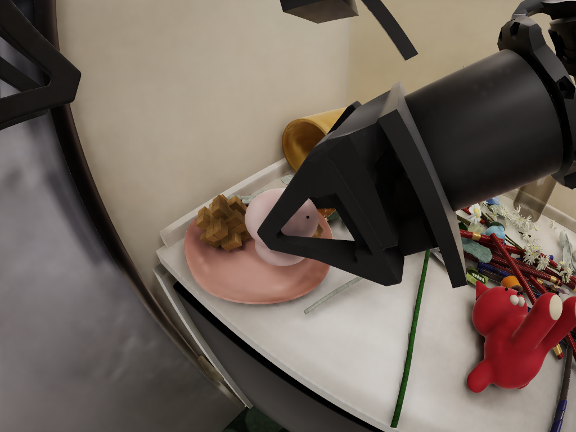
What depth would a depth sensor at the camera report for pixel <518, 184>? 6.8 centimetres.
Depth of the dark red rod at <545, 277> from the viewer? 19.0 centimetres.
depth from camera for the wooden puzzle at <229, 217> 24.0 centimetres.
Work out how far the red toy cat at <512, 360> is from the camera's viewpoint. 11.0 centimetres.
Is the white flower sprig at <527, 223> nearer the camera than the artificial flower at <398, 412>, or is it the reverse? The artificial flower.
